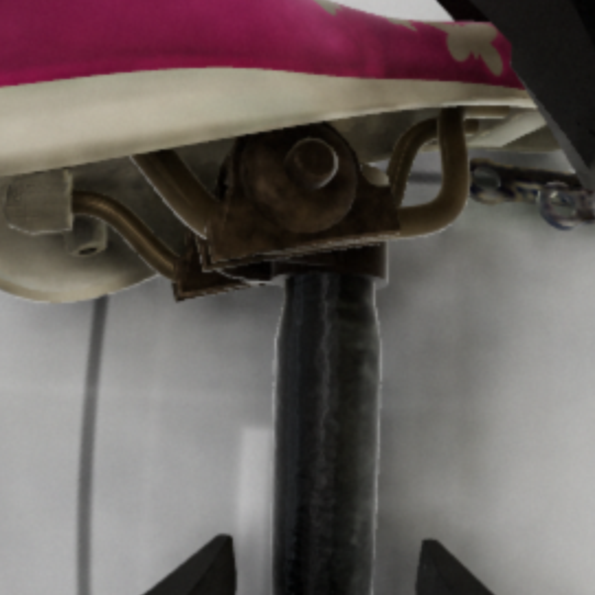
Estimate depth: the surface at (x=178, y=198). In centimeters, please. 8 centimeters or so.
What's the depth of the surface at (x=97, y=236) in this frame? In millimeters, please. 136 millimeters from the camera.
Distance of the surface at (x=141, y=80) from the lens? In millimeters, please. Its depth is about 54 millimeters.
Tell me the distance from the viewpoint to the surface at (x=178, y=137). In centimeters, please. That's 6 centimeters.
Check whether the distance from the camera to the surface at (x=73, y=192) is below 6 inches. Yes
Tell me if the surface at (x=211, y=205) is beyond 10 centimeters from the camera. No
